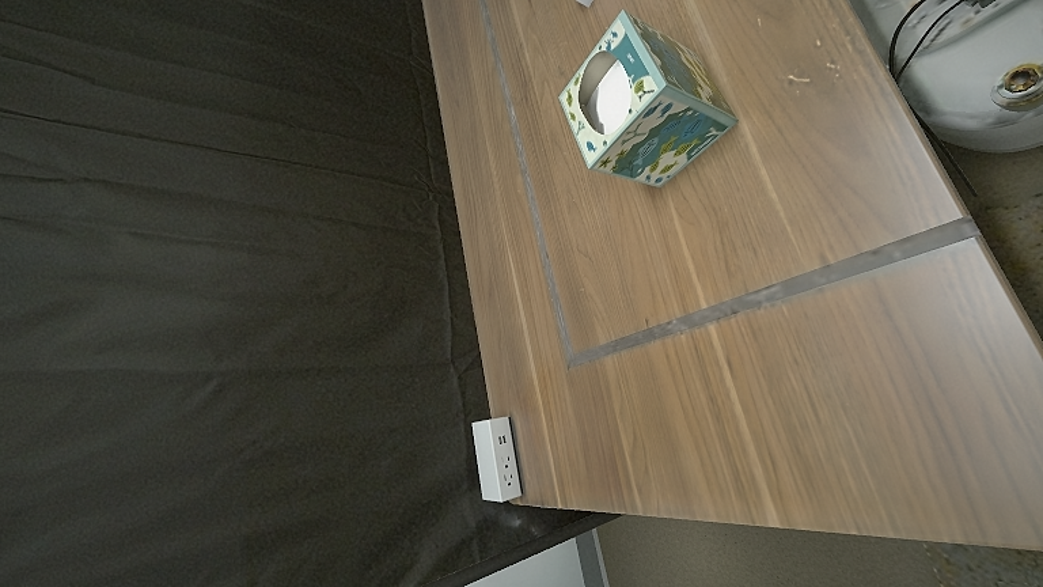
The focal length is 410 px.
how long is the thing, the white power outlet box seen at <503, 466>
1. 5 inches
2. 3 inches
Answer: 1. 5 inches
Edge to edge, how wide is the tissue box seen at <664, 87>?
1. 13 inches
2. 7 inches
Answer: 2. 7 inches
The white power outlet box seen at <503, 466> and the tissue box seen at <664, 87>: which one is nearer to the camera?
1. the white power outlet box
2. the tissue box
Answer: 2. the tissue box
